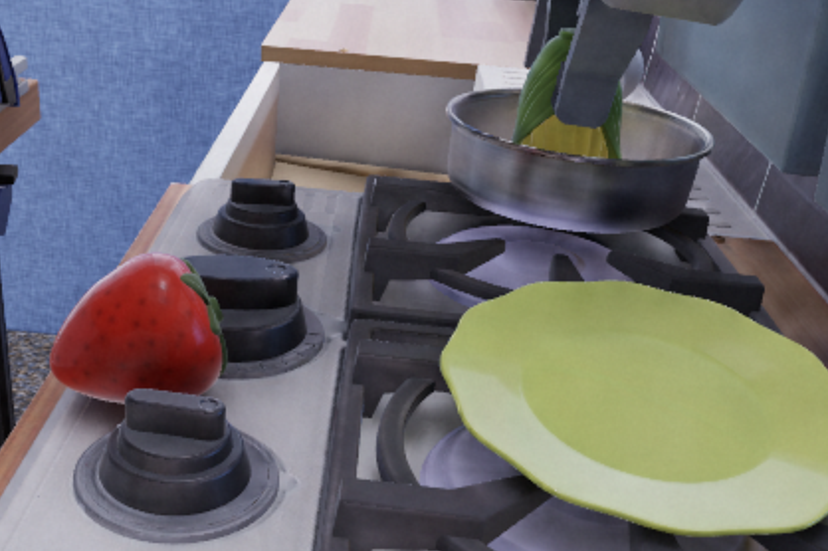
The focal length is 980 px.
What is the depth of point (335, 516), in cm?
20.3
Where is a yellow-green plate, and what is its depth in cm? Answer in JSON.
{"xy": [727, 407], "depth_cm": 23.5}
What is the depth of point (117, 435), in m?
0.23
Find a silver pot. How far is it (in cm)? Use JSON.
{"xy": [506, 171], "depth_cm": 34.0}
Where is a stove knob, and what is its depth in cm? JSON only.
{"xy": [276, 222], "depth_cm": 35.5}
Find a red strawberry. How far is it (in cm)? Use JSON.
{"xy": [117, 353], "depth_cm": 24.1}
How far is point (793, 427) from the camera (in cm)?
22.8
